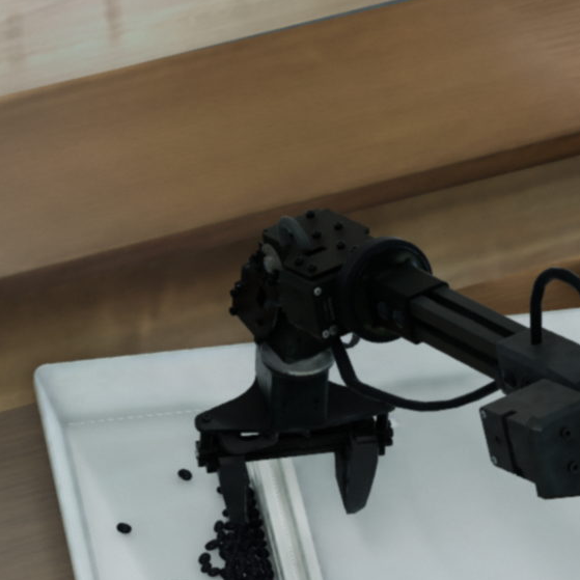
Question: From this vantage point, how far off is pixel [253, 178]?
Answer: 2.29m

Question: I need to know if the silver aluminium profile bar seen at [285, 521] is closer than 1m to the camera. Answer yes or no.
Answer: no

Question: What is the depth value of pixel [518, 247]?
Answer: 2.41m

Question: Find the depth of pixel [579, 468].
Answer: 1.83m

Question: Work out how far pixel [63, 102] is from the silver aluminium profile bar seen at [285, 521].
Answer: 0.26m

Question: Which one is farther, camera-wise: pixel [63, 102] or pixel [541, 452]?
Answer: pixel [63, 102]

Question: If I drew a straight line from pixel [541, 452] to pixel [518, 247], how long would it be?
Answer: 0.58m

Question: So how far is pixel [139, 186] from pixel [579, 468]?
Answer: 0.50m

